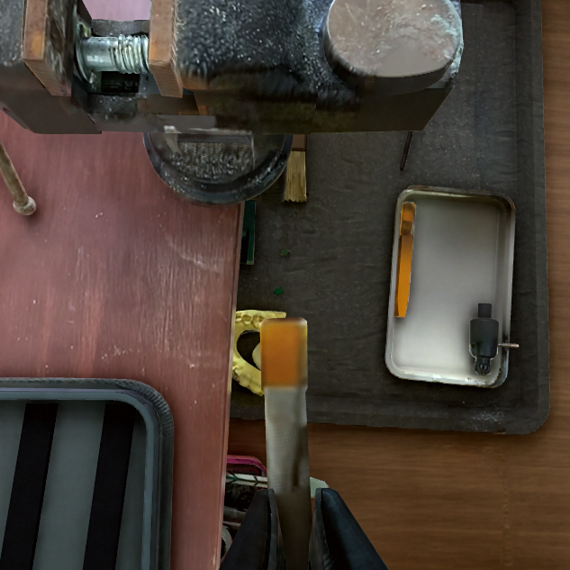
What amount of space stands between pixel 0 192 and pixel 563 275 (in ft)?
1.294

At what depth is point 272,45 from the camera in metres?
0.128

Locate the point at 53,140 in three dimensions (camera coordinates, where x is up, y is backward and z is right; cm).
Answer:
(6.5, -21.1, -10.4)

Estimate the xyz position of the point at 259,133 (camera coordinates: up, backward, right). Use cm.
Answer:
(5.5, -16.9, -0.9)

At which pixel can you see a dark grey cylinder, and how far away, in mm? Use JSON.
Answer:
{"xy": [484, 339], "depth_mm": 347}

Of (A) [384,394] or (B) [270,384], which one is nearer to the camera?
(B) [270,384]

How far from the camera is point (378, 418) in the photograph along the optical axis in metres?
0.346

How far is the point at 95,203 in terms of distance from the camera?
0.681 ft

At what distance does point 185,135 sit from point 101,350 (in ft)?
0.318

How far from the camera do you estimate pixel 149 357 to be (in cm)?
20.0

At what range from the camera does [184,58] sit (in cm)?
11.6

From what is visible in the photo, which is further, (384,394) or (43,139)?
(384,394)

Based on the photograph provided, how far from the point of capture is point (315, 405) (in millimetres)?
351

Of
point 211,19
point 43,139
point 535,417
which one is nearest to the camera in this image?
point 211,19

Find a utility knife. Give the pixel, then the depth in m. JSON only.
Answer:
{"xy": [401, 292], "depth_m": 0.362}

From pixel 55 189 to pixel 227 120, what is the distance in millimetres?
97

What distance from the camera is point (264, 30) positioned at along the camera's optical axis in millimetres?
126

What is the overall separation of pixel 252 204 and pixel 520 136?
23.0 cm

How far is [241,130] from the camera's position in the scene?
0.546 feet
